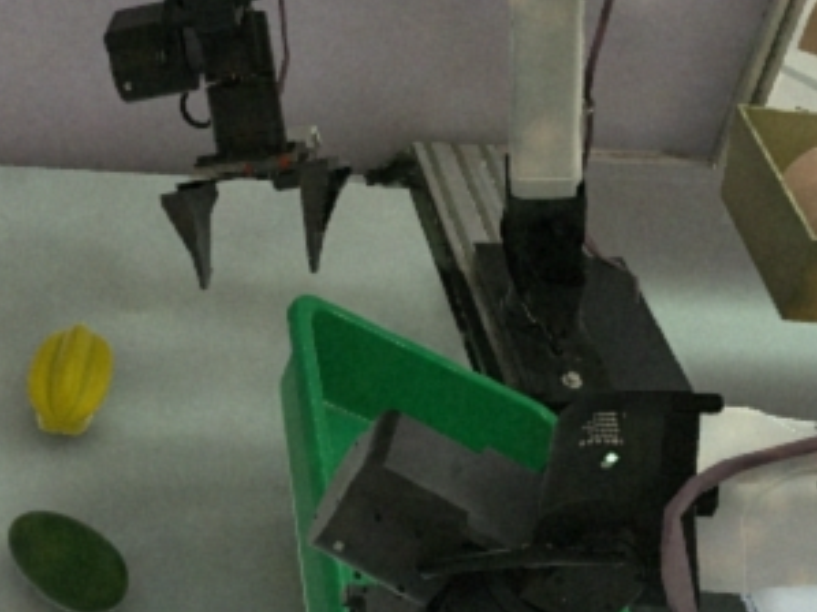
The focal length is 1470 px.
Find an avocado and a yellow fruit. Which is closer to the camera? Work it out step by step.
Avocado: pixel (58, 569), depth ≈ 97.0 cm
Yellow fruit: pixel (72, 372), depth ≈ 111.0 cm
Compare the depths: 97.0 < 111.0
Closer to the camera: avocado
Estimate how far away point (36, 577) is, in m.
0.980
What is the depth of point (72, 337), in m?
1.142
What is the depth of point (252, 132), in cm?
112.7
